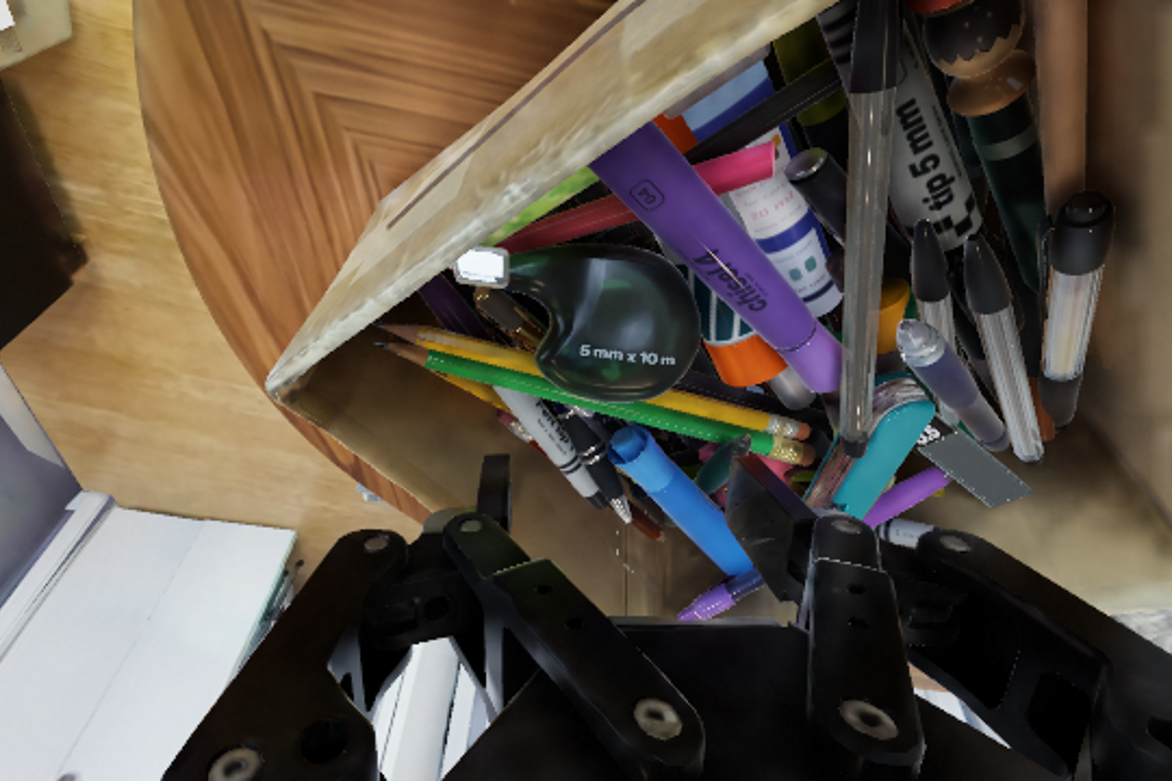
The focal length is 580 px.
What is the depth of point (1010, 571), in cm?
10.6
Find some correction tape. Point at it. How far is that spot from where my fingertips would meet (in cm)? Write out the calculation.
Where the fingertips would meet: pixel (613, 477), depth ≈ 17.1 cm
Correction tape: pixel (637, 341), depth ≈ 18.3 cm
Forward = object depth − fingertip depth = 18.3 − 17.1 = 1.2 cm
Right of the fingertips ≈ 0.9 cm
Down from the fingertips ≈ -4.1 cm
Total distance = √(forward² + right² + down²) = √(1.2² + 0.9² + (-4.1)²) = 4.4 cm
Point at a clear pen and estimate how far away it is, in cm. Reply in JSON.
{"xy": [871, 96], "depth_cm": 13.1}
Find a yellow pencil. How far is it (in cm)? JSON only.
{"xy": [495, 356], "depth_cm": 19.6}
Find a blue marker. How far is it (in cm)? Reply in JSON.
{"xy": [686, 495], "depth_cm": 23.4}
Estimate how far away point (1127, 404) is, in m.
0.18
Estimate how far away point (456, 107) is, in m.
0.21
